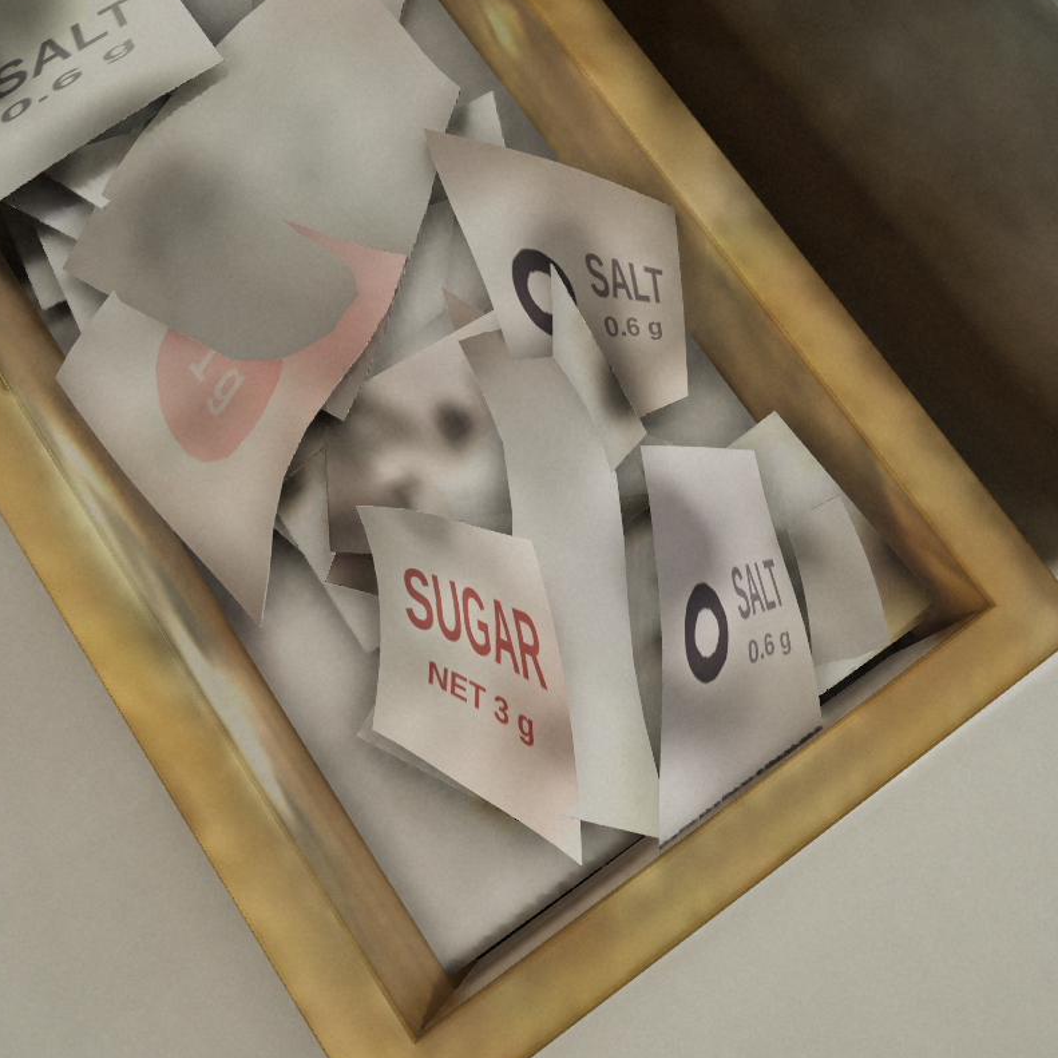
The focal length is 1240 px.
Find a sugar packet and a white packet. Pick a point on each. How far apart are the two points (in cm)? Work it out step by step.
Sugar packet: at (460, 668), depth ≈ 14.0 cm
White packet: at (314, 58), depth ≈ 15.6 cm
Offset in the image plane ≈ 7.7 cm
Depth offset = 15.6 − 14.0 = 1.6 cm
Distance = √(offset in the image plane² + depth offset²) = √(7.7² + 1.6²) = 7.9 cm
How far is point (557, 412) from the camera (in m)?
0.147
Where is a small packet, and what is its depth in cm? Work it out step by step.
Location: (613, 751)
Edge pixels: (527, 359), (629, 831)
Span in the image = √((629 − 527)² + (831 − 359)²) = 483 px
Actual span ≈ 5.6 cm
Depth = focal length × actual span ÷ span in the image = 1240 × 5.6 ÷ 483 = 14.4 cm
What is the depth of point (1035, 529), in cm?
15.6
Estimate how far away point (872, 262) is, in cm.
15.1
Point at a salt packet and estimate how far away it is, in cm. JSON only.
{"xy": [44, 35], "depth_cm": 14.9}
